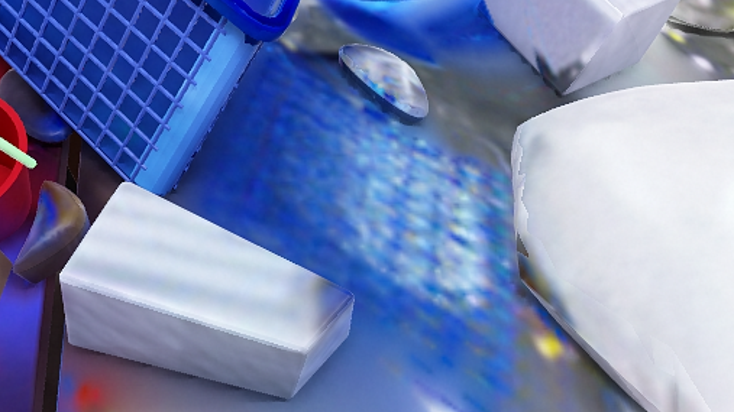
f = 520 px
Q1. I'm trying to figure out if the white box @ (265, 331) or the silvery grey oval disc @ (393, 73) is closer to the camera. Which?
A1. the white box

Q2. I'm trying to figure out if point (206, 2) or point (288, 185) is closer to the camera. Which?
A2. point (206, 2)

Q3. I'm trying to figure out if point (194, 379) or point (314, 59) is closer to the camera. Which?
A3. point (194, 379)

Q4. I'm trying to figure out if point (685, 171) or point (351, 106) is closer to the camera. Which?
A4. point (685, 171)

Q5. Estimate the distance that separates the white box @ (265, 331) and point (194, 379). (in cm)
A5. 9.4cm

